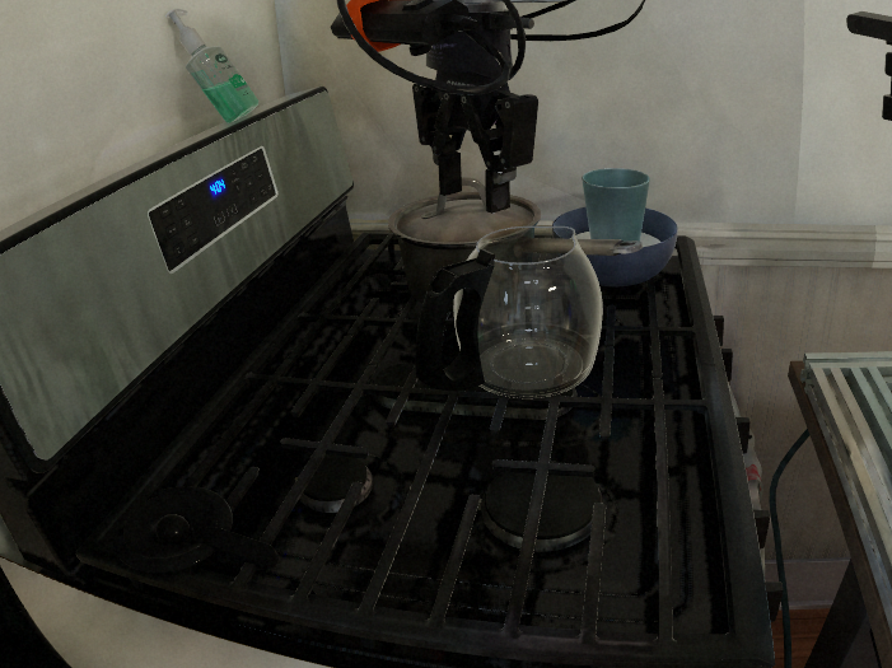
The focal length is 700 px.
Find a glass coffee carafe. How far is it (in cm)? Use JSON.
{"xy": [522, 312], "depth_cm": 63.3}
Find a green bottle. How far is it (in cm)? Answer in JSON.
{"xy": [209, 71], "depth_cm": 84.5}
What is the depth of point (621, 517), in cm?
58.5
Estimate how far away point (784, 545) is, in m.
1.29
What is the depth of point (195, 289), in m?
0.70
